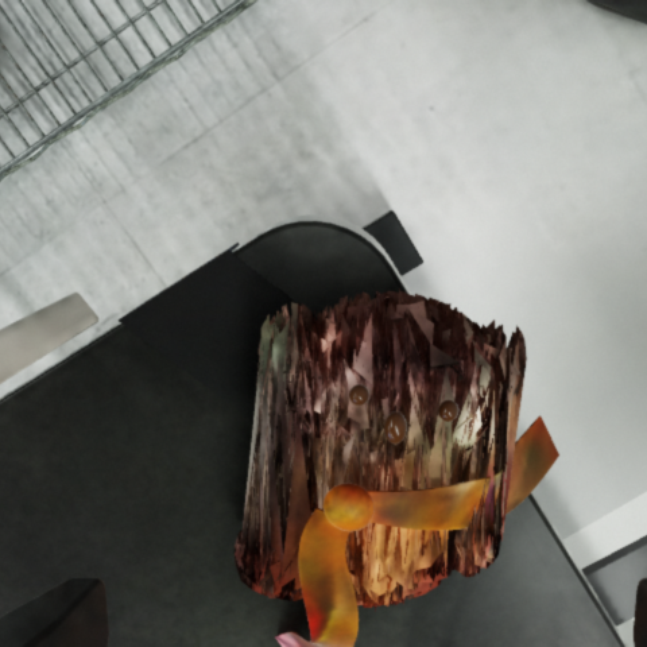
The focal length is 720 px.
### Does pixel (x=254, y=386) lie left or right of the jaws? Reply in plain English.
I'm going with left.

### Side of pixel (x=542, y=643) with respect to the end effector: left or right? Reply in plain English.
Confirmed: right.

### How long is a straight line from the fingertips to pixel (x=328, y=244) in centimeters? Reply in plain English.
About 6.6 cm from pixel (x=328, y=244).

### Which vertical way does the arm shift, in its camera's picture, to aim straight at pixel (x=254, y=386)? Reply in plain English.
Up, in the image.

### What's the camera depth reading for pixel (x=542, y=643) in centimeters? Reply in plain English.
Pixel (x=542, y=643) sits about 15.4 cm away.

